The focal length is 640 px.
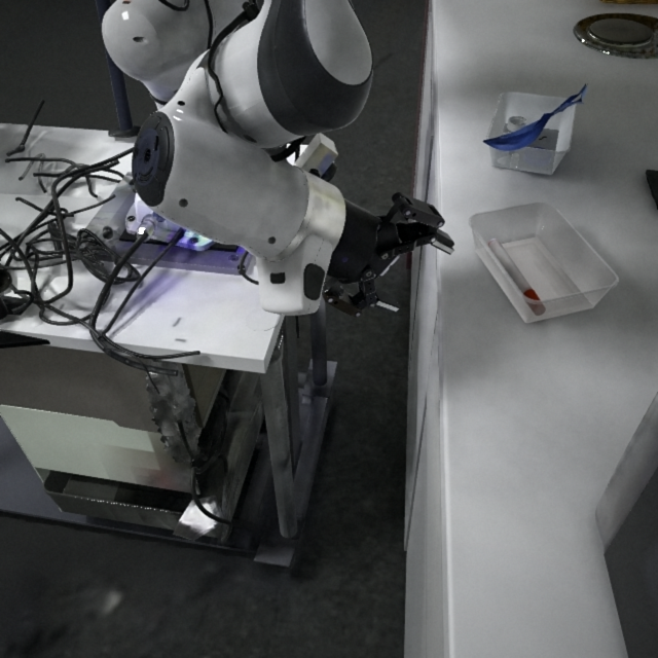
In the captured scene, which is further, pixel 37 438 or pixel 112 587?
pixel 112 587

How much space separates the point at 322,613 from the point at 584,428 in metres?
0.957

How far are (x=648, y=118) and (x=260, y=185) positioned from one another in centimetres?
82.4

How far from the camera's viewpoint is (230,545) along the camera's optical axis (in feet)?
4.693

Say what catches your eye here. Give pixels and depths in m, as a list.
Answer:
- clear plastic container (540,235): 0.828 m
- blue cloth (500,144): 0.900 m
- round metallic disc (615,29): 1.272 m

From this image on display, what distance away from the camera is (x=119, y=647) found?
4.419 feet

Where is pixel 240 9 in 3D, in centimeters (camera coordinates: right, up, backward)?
(-12.6, 45.2, -90.0)

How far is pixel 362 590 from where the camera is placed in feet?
4.647

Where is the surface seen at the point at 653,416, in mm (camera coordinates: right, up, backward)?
(223, -60, -436)

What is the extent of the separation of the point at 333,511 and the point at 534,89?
3.377 feet

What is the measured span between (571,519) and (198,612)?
1070 mm

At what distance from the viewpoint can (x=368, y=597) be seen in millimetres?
1405

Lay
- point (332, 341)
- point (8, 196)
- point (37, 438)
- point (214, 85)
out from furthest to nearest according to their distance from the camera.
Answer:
point (332, 341) > point (37, 438) > point (8, 196) > point (214, 85)

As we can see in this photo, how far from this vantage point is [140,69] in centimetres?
80.3

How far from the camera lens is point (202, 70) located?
516 mm

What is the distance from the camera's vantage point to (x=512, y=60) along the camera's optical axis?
1.215 meters

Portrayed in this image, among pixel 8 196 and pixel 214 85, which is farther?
pixel 8 196

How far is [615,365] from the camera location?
0.683 metres
